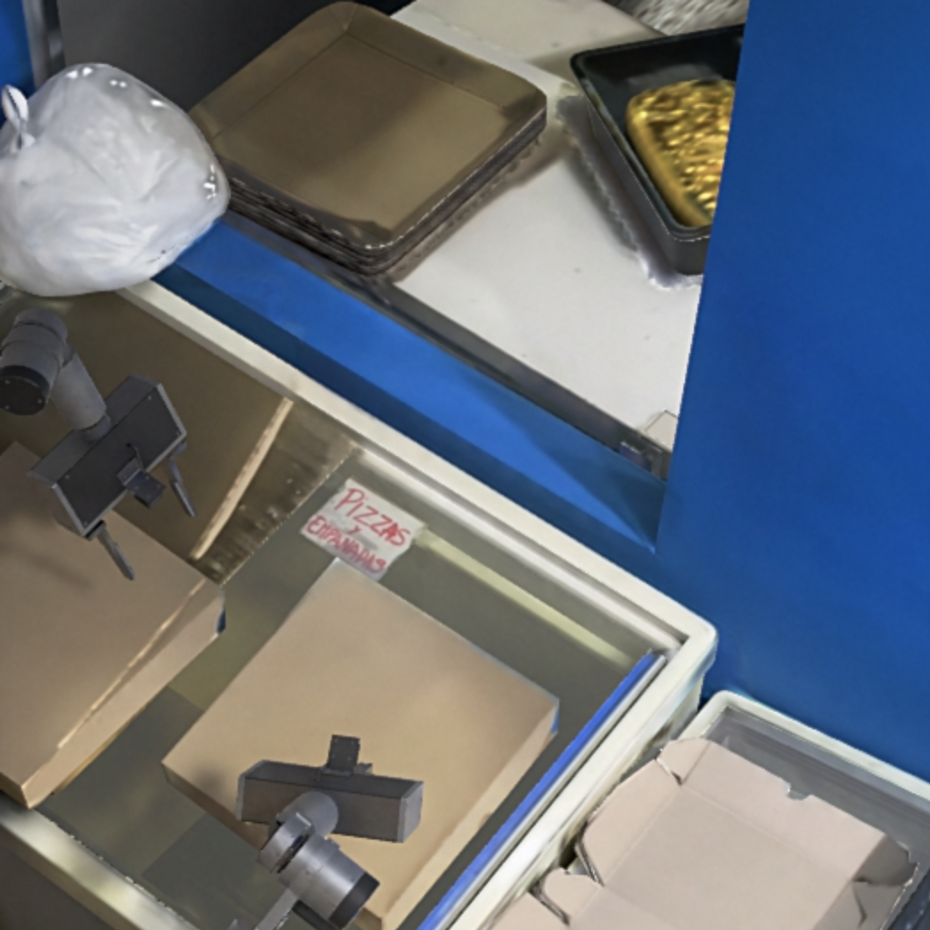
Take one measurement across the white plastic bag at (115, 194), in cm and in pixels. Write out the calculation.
Actual size ≈ 28.3 cm
Endpoints: (115, 67), (115, 289)
Size in the image = 289 - 67 = 222 px
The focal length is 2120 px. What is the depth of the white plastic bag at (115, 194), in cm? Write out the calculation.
Depth = focal length * actual size / size in the image = 2120 * 28.3 / 222 = 270.3 cm
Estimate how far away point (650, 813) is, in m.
2.352
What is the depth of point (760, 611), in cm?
238.1
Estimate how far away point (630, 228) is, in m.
2.813
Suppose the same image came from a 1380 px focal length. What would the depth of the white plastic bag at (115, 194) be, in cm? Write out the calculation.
Depth = focal length * actual size / size in the image = 1380 * 28.3 / 222 = 175.9 cm
